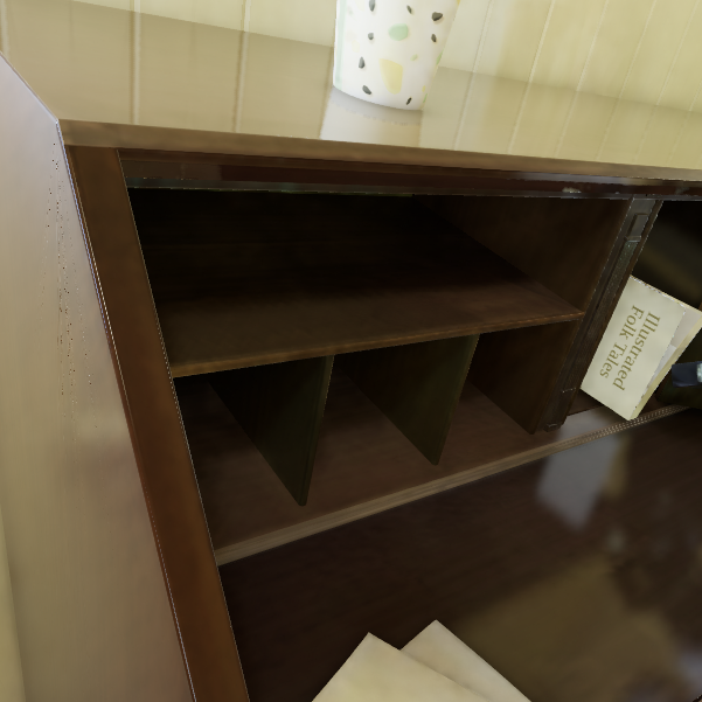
Question: Check which of the spot at pixel (442,119) and the spot at pixel (249,679) is farther from the camera.
A: the spot at pixel (249,679) B: the spot at pixel (442,119)
Answer: B

Question: What is the true 3D distance from the spot at pixel (493,214) to the spot at pixel (442,119)?
A: 47 cm B: 75 cm C: 29 cm D: 18 cm
Answer: D

Question: Am I right that the spot at pixel (493,214) is closer to the camera than the spot at pixel (180,564), or not?
A: Yes B: No
Answer: B

Question: If I'm looking through this camera, how far away is the spot at pixel (304,620)?
A: 22 cm B: 69 cm C: 39 cm D: 121 cm
Answer: C

Question: In three-dimensional space, how far apart are the spot at pixel (700,353) and the spot at pixel (249,679)?
A: 114 cm B: 54 cm
Answer: B

Question: Report the depth value at the spot at pixel (700,353).
A: 280 cm B: 66 cm C: 136 cm
Answer: B

Question: Depth to the spot at pixel (650,306), please.
A: 98 cm B: 60 cm
Answer: B

